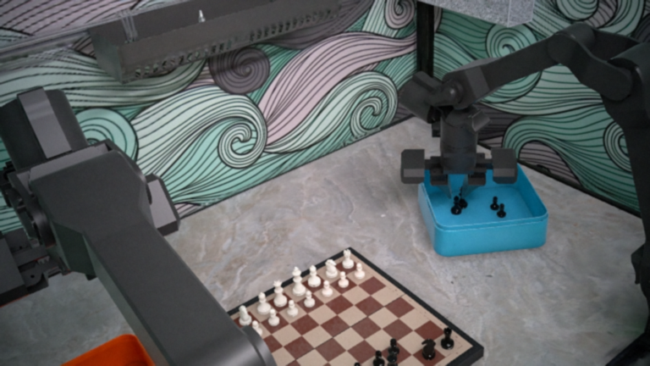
> how far away is the white chess king at (301, 291) from the camera in this shot
Around 96 cm
> How far is point (609, 330) from where the picture was taken?
Around 88 cm
> Taking depth into account, what's the distance between point (393, 1) and the white chess king at (301, 291)?
Around 71 cm
